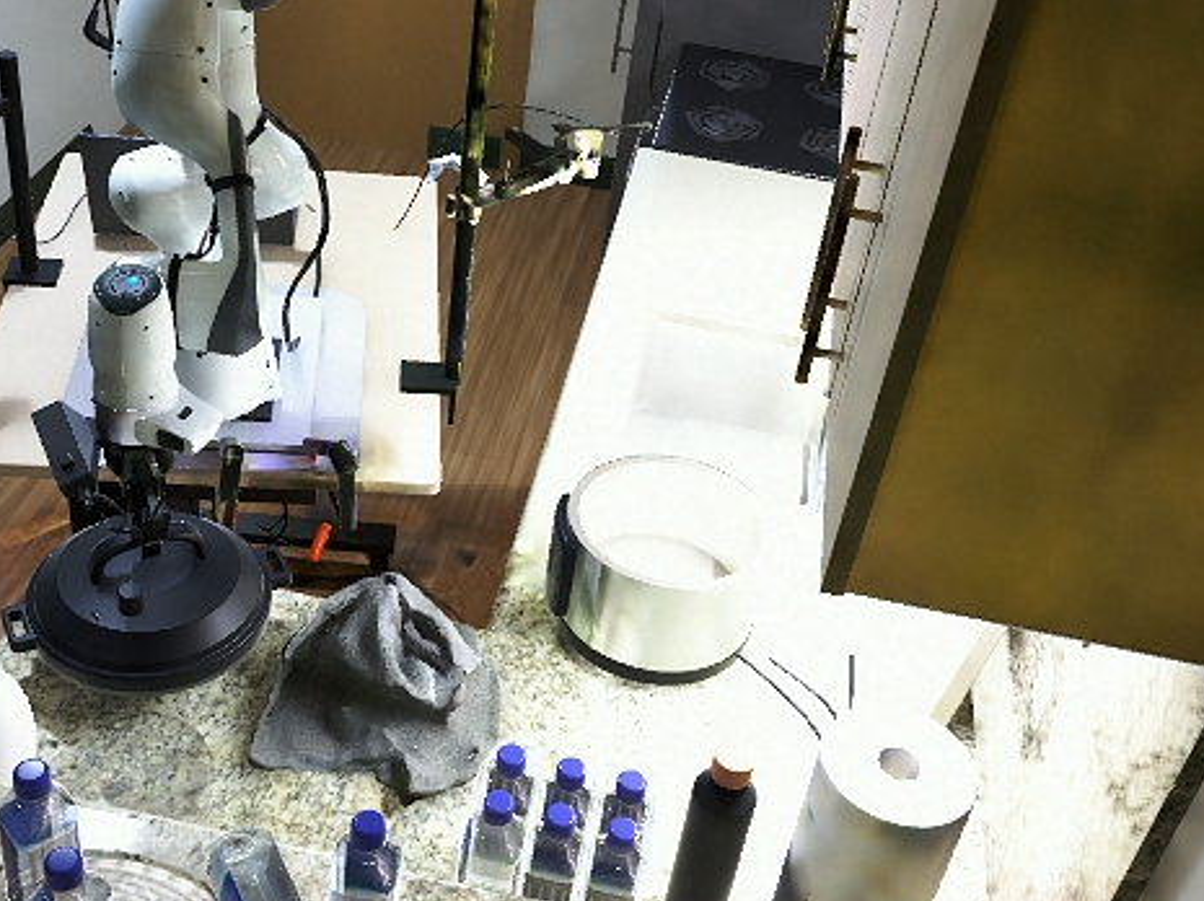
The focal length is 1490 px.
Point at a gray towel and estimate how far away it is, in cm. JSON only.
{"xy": [387, 710], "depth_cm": 172.7}
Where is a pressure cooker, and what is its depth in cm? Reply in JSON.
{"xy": [612, 576], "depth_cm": 176.8}
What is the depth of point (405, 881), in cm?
144.3
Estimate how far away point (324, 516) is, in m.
3.35
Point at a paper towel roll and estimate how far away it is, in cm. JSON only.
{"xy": [925, 780], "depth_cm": 140.2}
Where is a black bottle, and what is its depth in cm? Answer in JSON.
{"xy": [702, 834], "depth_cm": 148.9}
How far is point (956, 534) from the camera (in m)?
1.09
